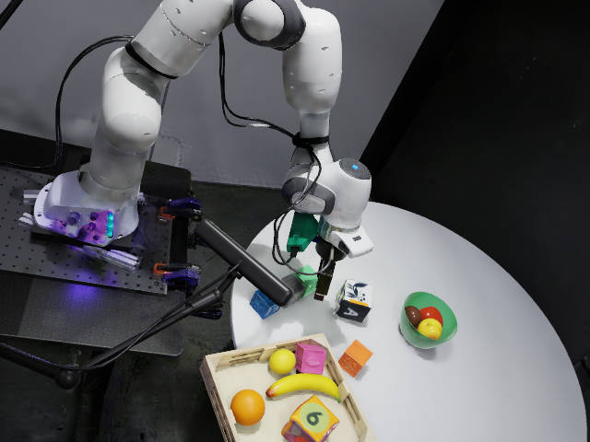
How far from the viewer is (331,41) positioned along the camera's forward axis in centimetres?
106.8

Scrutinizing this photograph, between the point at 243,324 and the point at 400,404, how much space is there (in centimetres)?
41.4

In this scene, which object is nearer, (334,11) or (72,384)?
(72,384)

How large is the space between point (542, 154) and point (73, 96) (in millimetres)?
1736

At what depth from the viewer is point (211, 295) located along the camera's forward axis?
87.9 centimetres

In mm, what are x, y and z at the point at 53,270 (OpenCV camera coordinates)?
(-510, 104, 1295)

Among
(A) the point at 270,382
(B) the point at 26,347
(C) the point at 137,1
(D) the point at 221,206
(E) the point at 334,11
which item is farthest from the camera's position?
(D) the point at 221,206

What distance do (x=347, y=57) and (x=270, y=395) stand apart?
5.315ft

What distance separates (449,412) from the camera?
148.0 centimetres

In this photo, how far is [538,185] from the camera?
2.106m

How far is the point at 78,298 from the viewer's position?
4.213 ft

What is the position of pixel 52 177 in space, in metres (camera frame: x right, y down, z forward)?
(-0.584, -0.105, 1.477)

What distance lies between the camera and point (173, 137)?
262.1 cm

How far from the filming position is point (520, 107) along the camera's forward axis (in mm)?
2216

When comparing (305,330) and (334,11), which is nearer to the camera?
(305,330)

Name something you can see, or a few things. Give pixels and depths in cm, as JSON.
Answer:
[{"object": "green bowl", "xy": [418, 300], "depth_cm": 163.4}, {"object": "pink block", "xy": [303, 354], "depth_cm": 136.2}, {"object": "small orange-red block", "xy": [352, 362], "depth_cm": 143.1}, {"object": "banana", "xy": [296, 384], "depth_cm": 134.3}, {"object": "orange fruit", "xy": [241, 405], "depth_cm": 123.1}, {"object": "yellow lemon", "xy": [284, 366], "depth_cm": 135.1}]

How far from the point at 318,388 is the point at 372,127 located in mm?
1712

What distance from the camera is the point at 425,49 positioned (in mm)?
2591
